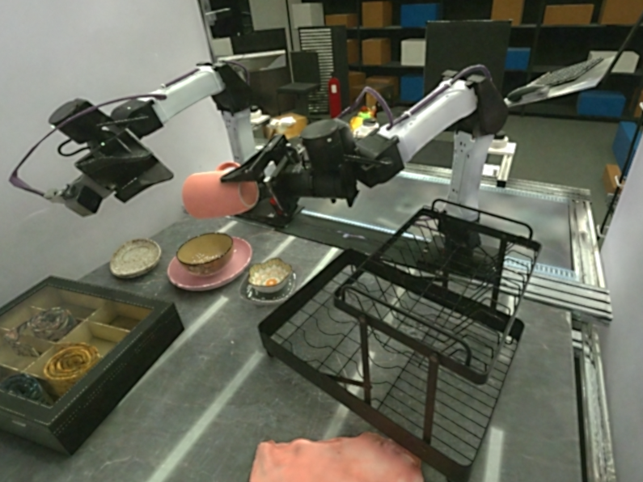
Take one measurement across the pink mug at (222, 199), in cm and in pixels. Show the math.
True span ~ 8.1 cm
Edges: (212, 171), (228, 215)
Apparent span = sqrt((228 - 212)**2 + (215 - 171)**2) = 47 px
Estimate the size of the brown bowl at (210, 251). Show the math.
True span ~ 13.3 cm
Edges: (176, 253), (233, 253)
Apparent span = 233 - 176 = 57 px
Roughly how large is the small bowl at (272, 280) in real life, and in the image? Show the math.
True span ~ 9.9 cm
Edges: (249, 283), (291, 268)
Apparent span = sqrt((291 - 249)**2 + (283 - 268)**2) = 45 px
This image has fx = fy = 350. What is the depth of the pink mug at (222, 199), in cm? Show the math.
Depth = focal length * true span / apparent span = 350 * 8.1 / 47 = 60.3 cm
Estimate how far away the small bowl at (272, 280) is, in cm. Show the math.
Depth = focal length * true span / apparent span = 350 * 9.9 / 45 = 77.0 cm
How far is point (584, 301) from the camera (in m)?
0.762
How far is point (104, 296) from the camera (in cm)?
71.7
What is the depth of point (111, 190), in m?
0.657
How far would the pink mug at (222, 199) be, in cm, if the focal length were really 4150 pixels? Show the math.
Depth = focal length * true span / apparent span = 4150 * 8.1 / 47 = 715.2 cm
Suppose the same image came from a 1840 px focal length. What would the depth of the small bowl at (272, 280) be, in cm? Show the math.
Depth = focal length * true span / apparent span = 1840 * 9.9 / 45 = 404.8 cm
